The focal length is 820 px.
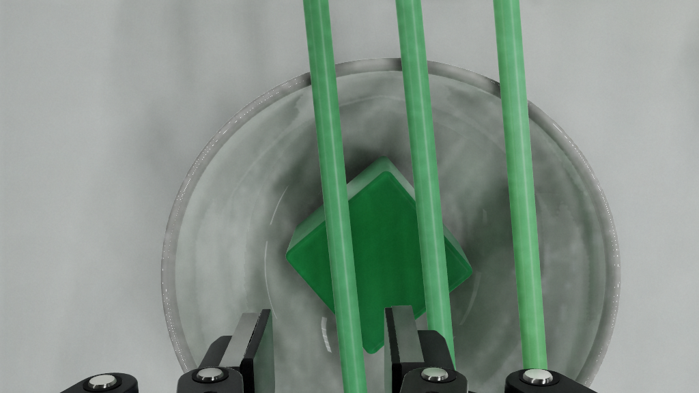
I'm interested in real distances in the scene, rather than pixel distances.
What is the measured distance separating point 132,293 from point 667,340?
0.24m

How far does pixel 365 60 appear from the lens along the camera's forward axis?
0.859 ft

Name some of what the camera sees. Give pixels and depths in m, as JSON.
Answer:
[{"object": "green stick", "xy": [336, 229], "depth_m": 0.263}]

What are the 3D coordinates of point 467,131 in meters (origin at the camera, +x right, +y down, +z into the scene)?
(0.046, -0.025, 0.321)

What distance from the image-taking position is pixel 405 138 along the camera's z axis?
1.091 ft

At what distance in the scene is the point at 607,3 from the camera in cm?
33.7

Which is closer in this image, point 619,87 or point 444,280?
point 444,280

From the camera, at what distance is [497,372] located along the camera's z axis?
1.065 ft

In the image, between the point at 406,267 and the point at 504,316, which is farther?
the point at 504,316

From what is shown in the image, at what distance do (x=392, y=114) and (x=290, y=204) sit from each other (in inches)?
2.23

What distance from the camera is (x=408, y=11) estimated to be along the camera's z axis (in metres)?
0.25

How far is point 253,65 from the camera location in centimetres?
34.3

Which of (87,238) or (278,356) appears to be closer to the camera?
(278,356)

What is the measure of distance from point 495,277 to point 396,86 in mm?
94

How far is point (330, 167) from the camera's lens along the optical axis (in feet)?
0.85

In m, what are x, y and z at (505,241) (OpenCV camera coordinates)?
(0.064, 0.018, 0.336)

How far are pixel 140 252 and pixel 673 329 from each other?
0.23 m

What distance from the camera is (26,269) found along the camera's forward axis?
360 mm
